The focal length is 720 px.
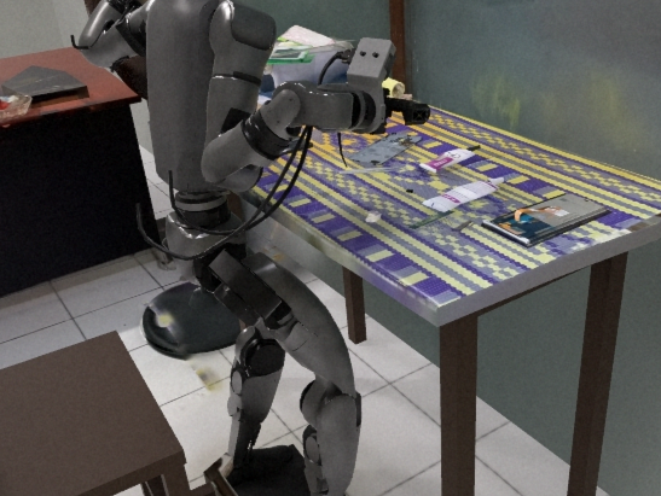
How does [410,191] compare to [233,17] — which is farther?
[410,191]

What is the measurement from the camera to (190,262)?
119.3 cm

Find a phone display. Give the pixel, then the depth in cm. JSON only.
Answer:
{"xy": [485, 223], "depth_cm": 107.3}

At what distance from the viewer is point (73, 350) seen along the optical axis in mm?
1449

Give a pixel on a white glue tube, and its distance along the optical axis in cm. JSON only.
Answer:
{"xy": [458, 194], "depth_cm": 115.3}

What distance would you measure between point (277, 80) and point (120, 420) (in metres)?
0.794

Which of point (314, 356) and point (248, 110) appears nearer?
point (248, 110)

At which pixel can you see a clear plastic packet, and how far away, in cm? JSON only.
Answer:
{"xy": [432, 228], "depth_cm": 107.8}

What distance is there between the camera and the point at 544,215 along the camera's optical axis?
1074mm

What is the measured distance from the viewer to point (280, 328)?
3.985ft

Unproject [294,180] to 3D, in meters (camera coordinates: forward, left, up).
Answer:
(0.970, 0.048, 0.090)

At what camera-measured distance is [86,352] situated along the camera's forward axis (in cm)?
143.8

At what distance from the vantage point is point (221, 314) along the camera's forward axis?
2265mm

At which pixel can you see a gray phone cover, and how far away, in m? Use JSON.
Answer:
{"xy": [384, 147], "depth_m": 1.399}

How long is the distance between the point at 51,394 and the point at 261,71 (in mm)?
735

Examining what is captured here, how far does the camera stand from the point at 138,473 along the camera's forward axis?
3.753 feet

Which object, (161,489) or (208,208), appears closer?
(208,208)

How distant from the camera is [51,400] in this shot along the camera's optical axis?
131.5 cm

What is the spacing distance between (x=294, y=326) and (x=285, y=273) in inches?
3.79

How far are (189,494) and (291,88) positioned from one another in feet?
2.333

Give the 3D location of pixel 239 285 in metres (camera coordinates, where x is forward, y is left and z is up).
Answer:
(1.153, 0.144, -0.060)
